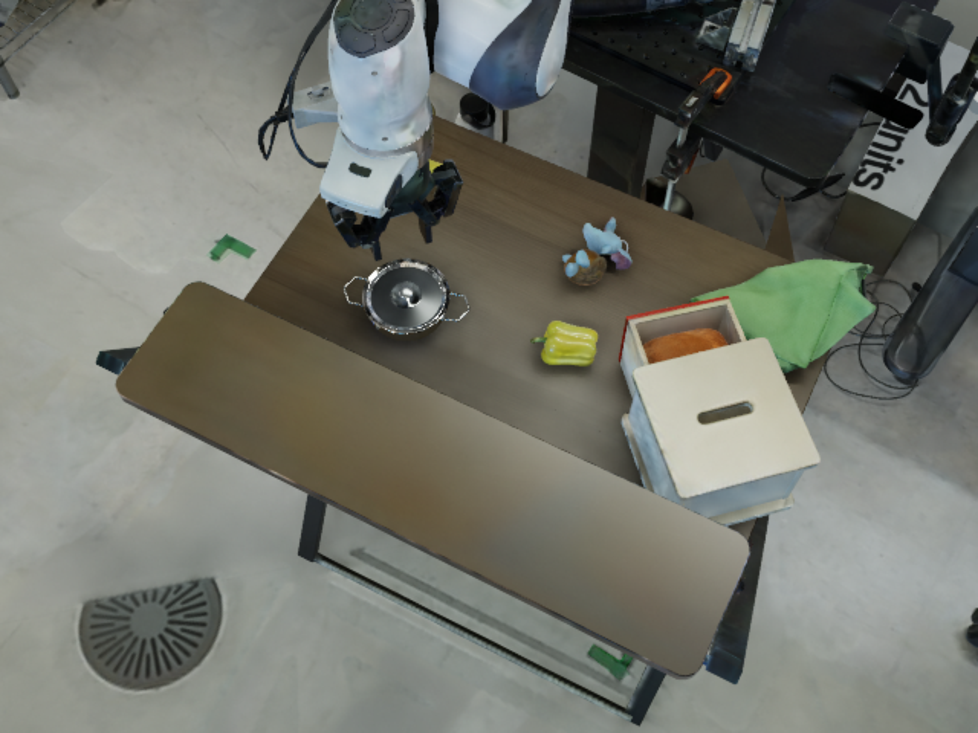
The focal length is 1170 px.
Would the silver cookware at pixel (x=395, y=301) make it through a 18 centimeters-wide passage? Write 1 for yes and 0 for no.
Answer: 1
What's the depth of the yellow bell pepper in this frame? Answer in a sentence.
Answer: Along the camera's viewing axis, the yellow bell pepper is 129 centimeters out.
